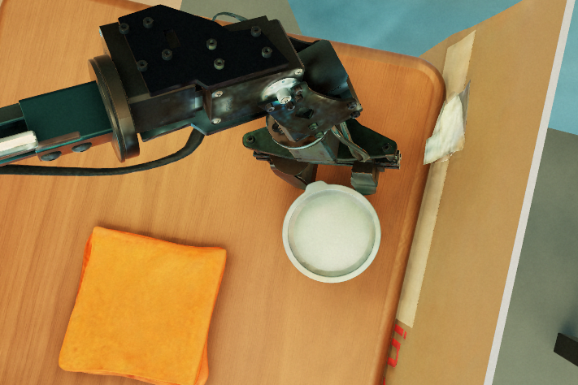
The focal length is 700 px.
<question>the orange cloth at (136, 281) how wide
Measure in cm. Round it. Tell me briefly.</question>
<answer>Around 10 centimeters across.</answer>
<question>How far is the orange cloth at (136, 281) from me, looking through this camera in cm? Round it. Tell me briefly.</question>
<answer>Its depth is about 52 centimeters.</answer>
